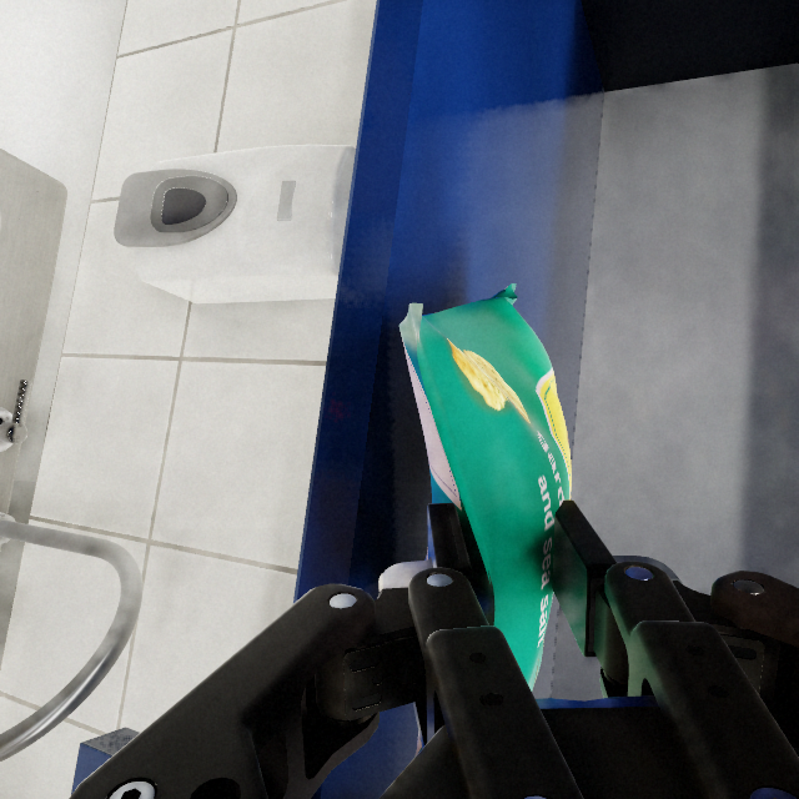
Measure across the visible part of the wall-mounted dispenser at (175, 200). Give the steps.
Physical span ≈ 7.7 cm
Edges: (175, 168), (175, 245)
Span in pixels = 245 − 168 = 77 px
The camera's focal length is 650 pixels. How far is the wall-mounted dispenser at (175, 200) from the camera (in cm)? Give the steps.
Distance from the camera = focal length × physical span / span in pixels = 650 × 7.7 / 77 = 65.0 cm
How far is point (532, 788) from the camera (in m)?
0.072
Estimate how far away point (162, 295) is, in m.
0.757
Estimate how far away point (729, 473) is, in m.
0.459
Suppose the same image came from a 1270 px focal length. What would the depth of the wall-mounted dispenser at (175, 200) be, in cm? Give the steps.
Distance from the camera = focal length × physical span / span in pixels = 1270 × 7.7 / 77 = 127.0 cm
